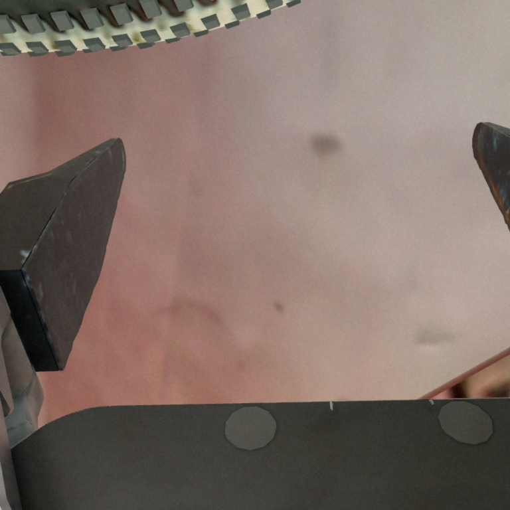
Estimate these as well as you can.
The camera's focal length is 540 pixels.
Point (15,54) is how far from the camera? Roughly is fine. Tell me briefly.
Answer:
Point (15,54) sits about 22 cm away.
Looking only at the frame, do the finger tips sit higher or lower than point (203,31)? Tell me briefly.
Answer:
The finger tips are lower in the frame.
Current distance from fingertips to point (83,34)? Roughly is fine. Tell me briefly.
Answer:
The gap is 11 cm.
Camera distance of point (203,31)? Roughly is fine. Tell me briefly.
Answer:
About 21 cm from the camera.
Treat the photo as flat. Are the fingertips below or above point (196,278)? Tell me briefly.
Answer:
The fingertips appear above point (196,278) in the photo.
